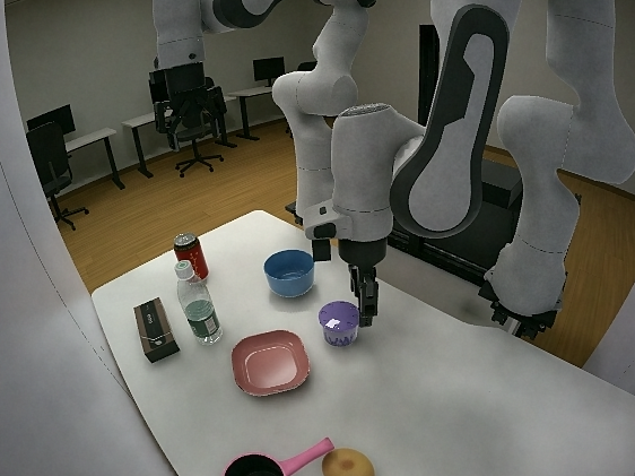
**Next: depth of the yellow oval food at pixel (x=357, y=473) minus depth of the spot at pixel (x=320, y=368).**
Around -210 mm

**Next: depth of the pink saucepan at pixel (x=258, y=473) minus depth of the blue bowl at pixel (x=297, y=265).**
Around -395 mm

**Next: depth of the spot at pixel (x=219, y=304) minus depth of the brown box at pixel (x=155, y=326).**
Around 100 mm

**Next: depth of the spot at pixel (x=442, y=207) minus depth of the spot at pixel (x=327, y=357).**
Around -257 mm

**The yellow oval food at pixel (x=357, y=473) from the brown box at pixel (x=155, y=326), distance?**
Around 476 mm

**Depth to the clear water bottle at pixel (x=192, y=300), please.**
Around 535 mm

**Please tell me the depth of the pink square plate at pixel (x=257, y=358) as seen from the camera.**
Around 565 mm

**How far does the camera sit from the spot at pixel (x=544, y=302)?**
Around 519 mm

